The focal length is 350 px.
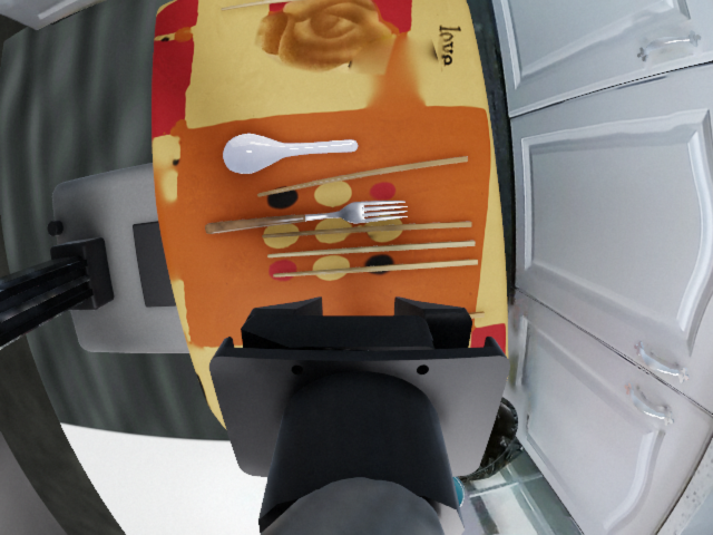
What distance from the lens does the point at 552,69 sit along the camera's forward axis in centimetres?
56.0

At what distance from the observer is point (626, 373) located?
1.484 ft

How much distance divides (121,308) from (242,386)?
83.5 cm

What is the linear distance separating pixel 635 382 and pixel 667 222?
0.853ft

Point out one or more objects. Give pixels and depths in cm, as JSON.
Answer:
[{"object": "fork", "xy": [359, 216], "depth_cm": 37.7}, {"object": "white soup spoon", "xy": [256, 146], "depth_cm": 35.0}, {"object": "wooden chopstick", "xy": [399, 268], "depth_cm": 38.8}]

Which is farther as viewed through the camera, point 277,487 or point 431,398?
point 431,398

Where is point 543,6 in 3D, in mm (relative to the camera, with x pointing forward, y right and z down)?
(516, 382, -534)

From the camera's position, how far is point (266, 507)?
0.242ft

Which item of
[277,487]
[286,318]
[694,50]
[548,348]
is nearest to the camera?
[277,487]

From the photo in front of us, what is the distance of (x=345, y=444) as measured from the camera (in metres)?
0.081

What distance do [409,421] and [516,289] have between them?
87.2cm

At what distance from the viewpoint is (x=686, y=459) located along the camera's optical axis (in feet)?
0.952

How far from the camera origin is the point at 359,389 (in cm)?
10.1

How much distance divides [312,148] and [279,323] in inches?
10.62

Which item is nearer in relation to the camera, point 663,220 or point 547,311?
point 663,220

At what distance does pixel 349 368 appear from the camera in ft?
0.356

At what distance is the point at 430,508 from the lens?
0.217 feet

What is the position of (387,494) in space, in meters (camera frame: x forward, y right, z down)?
(0.064, 0.006, 0.048)
